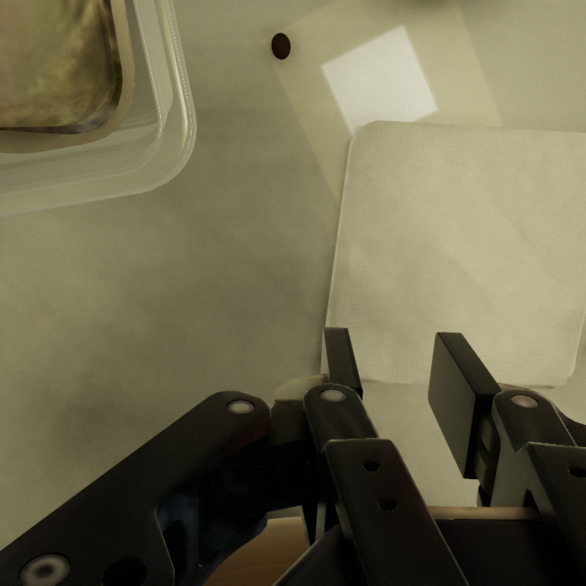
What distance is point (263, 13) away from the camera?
263 mm

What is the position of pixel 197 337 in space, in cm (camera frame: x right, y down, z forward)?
(-4.8, 2.2, 30.4)

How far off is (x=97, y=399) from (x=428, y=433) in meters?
0.172

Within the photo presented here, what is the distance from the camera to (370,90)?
0.272 metres

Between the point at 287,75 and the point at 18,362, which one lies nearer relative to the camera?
the point at 287,75

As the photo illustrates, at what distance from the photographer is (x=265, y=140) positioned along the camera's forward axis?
0.277 meters

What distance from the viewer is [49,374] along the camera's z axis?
0.308 meters

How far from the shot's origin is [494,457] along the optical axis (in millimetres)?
131

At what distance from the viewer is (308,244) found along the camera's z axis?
0.956 ft

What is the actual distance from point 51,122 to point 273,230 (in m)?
0.116

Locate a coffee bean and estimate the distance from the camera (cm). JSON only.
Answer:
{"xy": [280, 49], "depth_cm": 26.1}

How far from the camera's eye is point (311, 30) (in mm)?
265

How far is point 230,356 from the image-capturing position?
30.7cm

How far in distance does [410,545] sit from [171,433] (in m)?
0.047

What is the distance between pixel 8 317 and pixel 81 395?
2.08 inches

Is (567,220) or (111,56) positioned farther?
(567,220)

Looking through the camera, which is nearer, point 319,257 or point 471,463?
point 471,463

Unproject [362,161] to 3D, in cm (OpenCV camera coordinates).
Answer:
(3.2, -6.0, 27.9)
